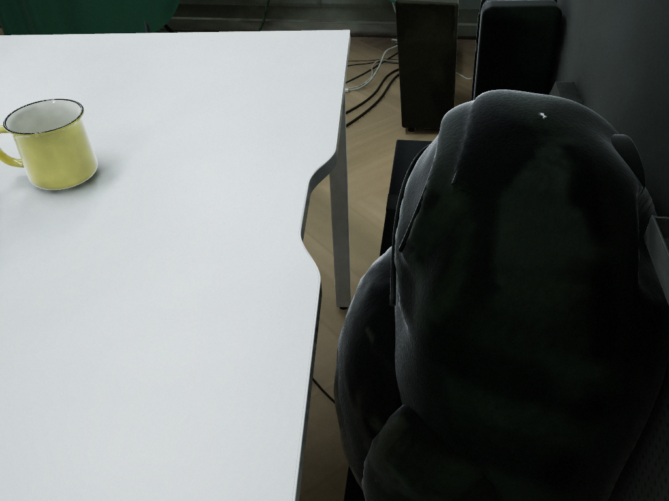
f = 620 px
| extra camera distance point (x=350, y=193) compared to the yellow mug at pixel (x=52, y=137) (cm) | 130.6 |
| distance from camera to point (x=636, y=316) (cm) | 41.4 |
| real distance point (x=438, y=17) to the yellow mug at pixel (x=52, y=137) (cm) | 159.0 |
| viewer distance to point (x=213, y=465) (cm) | 49.0 |
